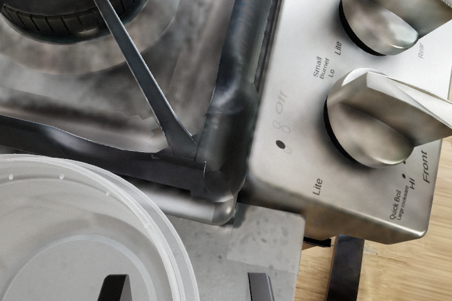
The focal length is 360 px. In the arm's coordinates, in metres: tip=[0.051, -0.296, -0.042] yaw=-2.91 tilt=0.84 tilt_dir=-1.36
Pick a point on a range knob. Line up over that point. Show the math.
Range knob: pixel (389, 0)
Spot straight below the gripper: (190, 292)
Offset right in the picture ≈ 0.102 m
Offset up in the picture ≈ 0.142 m
Picture right, in the arm's axes = (cos(yaw), sin(yaw)) = (cos(-2.91), sin(-2.91)) = (-0.973, -0.230)
Picture up, in the arm's axes = (-sin(yaw), cos(yaw)) = (0.230, -0.973)
Move = offset right · picture right + offset up · picture up = 0.102 · (-0.973, -0.230) + 0.142 · (0.230, -0.973) = (-0.067, -0.162) m
Target = tip + move = (0.051, -0.296) + (-0.067, -0.162) = (-0.016, -0.458) m
Length of the move = √((-0.067)² + (-0.162)²) = 0.175 m
Lined up before the move (within 0.02 m)? 0.175 ≥ 0.02, so no
